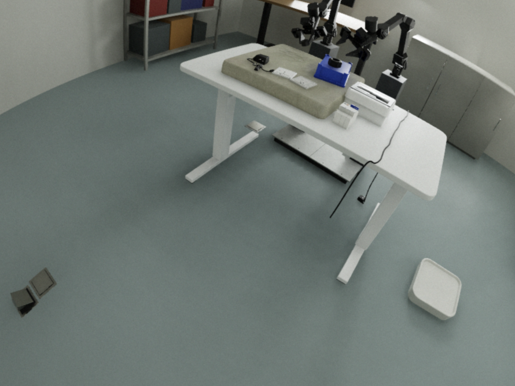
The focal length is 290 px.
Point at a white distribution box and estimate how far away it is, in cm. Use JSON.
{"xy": [367, 98], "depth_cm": 111.8}
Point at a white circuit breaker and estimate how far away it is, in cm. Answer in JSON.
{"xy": [345, 121], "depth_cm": 105.6}
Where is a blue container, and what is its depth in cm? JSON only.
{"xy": [339, 80], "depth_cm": 120.1}
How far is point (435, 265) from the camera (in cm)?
152.0
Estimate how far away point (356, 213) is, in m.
1.753
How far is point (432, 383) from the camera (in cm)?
106.0
